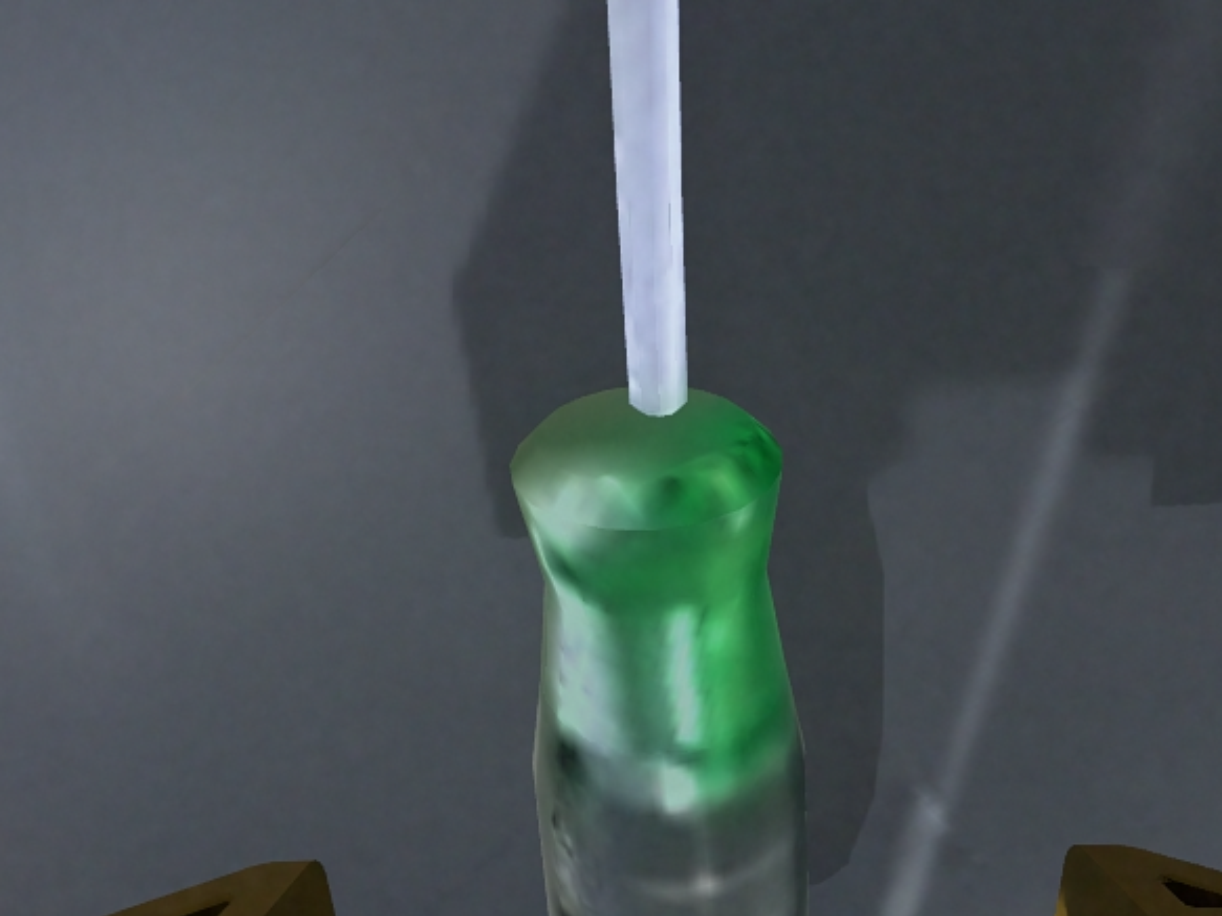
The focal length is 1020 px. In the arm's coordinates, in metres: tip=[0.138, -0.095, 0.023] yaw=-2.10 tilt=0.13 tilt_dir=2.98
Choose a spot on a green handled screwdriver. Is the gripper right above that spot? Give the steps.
Green handled screwdriver: at (638, 497)
Where the gripper would land: (686, 773)
Error right in the picture ≈ -0.003 m
Error up in the picture ≈ 0.032 m
Picture right, in the arm's axes = (cos(yaw), sin(yaw)) = (cos(-2.10), sin(-2.10)) = (-0.505, -0.863)
Picture up, in the arm's axes = (-sin(yaw), cos(yaw)) = (0.863, -0.505)
Move = error right × picture right + error up × picture up = -0.003 × (-0.505, -0.863) + 0.032 × (0.863, -0.505) = (0.029, -0.014) m
Target = tip + move = (0.138, -0.095) + (0.029, -0.014) = (0.167, -0.109) m
Length of the move = √(0.029² + (-0.014)²) = 0.032 m
Lined up (within 0.02 m)? 0.032 ≥ 0.02, so no
